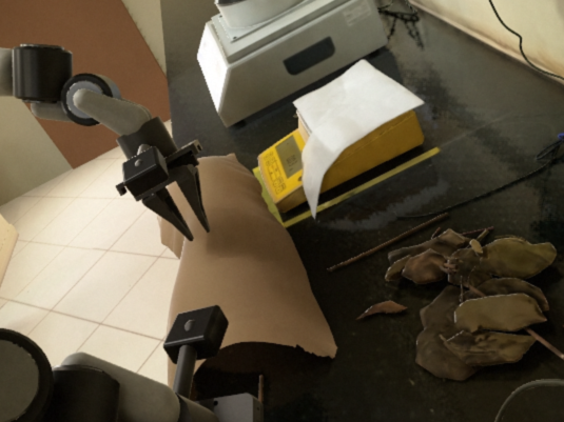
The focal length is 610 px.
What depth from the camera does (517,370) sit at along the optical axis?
20.72 inches

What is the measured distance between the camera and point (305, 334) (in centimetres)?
64.1

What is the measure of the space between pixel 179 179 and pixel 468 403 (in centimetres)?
37.4

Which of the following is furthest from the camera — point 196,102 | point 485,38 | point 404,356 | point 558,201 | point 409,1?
point 196,102

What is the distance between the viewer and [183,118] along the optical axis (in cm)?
135.3

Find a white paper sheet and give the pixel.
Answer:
(360,96)

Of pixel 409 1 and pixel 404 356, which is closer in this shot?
pixel 404 356

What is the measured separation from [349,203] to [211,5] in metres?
1.486

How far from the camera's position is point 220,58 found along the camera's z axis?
1201mm

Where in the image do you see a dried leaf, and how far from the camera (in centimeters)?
(469, 260), 62.1 centimeters

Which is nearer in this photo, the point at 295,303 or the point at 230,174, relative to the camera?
the point at 295,303

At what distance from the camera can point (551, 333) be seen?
1.775ft

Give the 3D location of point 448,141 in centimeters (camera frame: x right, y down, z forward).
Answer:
(22.6, -9.4, 84.1)

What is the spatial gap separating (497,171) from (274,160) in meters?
0.333

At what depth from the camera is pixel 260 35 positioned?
114.8cm

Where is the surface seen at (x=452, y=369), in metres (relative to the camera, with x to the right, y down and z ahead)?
(0.151, 0.141, 0.546)

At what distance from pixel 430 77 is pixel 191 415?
759mm

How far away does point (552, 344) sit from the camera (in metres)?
0.532

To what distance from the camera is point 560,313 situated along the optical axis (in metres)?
0.554
